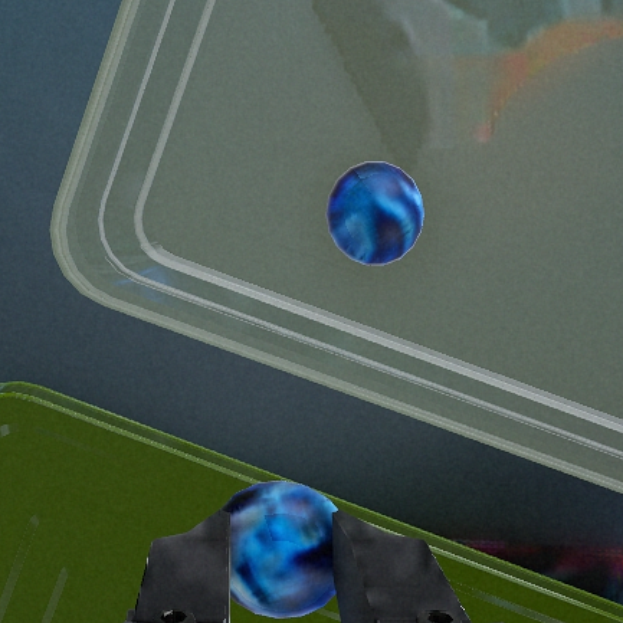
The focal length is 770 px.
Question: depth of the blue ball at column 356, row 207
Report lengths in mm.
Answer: 208 mm

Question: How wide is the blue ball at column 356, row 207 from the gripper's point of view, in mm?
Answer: 27 mm

